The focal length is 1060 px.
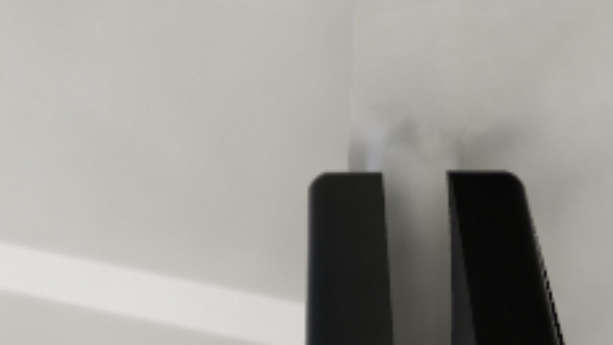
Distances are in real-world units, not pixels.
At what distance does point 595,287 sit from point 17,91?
0.098 meters

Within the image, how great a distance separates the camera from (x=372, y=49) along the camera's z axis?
0.096 m

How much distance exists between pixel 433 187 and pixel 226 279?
0.303 feet

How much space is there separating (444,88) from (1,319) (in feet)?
0.399

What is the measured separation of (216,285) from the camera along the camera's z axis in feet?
0.592

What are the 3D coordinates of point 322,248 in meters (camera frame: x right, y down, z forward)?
(0.001, 0.006, 0.085)

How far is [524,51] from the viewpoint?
98mm

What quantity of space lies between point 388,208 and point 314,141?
0.242ft

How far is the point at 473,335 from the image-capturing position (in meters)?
0.079

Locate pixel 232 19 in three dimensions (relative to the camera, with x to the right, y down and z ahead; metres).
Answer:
(-0.011, -0.023, 0.159)

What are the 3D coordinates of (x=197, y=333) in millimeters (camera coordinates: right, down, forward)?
(-19, 28, 185)

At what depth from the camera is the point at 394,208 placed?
0.301 feet

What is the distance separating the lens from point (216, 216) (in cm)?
17.4

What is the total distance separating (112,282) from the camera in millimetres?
184

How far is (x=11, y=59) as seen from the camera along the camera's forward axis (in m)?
0.169

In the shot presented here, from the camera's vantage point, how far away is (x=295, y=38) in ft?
0.520
